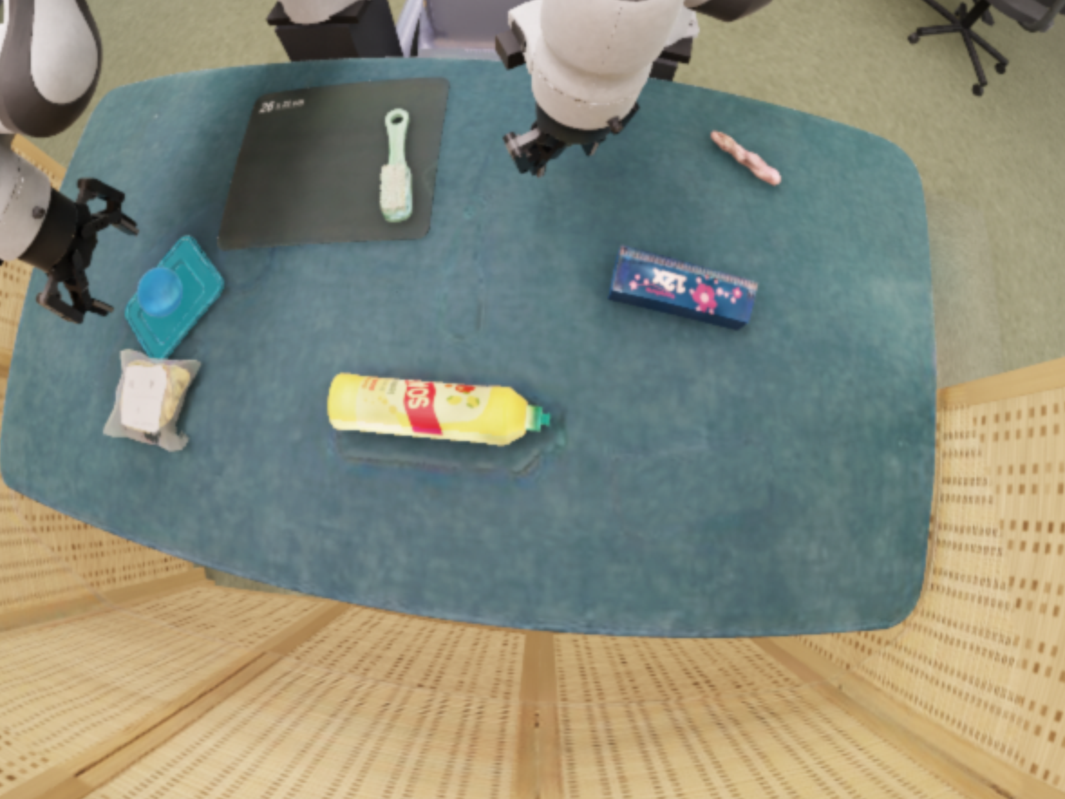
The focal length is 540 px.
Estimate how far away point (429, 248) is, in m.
0.595
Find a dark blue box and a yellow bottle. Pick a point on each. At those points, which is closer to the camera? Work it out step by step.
Dark blue box: pixel (680, 282), depth ≈ 57.2 cm
Yellow bottle: pixel (452, 402), depth ≈ 51.0 cm
Depths: 51.0 < 57.2
Closer to the camera: yellow bottle
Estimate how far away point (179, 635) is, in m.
0.721
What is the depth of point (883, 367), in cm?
61.2
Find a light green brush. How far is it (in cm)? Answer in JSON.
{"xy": [393, 212], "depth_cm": 58.7}
